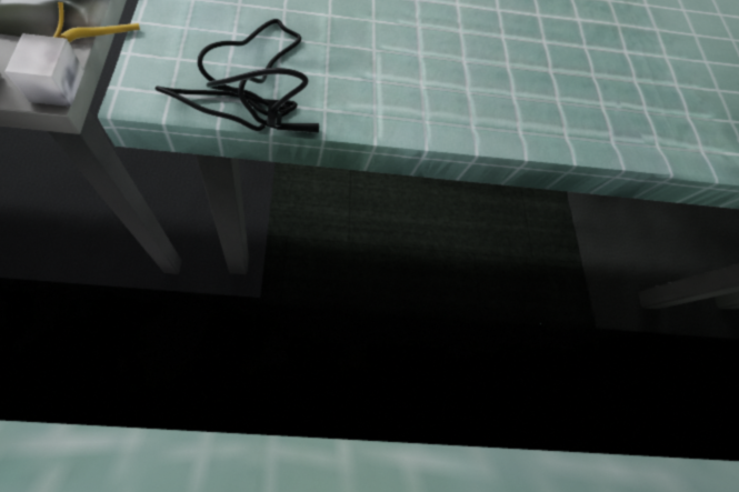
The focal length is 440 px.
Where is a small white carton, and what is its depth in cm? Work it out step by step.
Pixel: (49, 63)
Opposite edges: (40, 103), (48, 36)
Size in the image = sqrt((48 - 40)^2 + (103 - 36)^2) = 67 px
True size: about 5.6 cm
Distance = focal length * true size / size in the image = 440 * 5.6 / 67 = 36.8 cm
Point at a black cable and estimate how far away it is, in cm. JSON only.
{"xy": [251, 97], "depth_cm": 39.9}
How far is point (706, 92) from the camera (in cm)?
47.2
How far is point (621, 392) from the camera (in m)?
1.056
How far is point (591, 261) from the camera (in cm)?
119.3
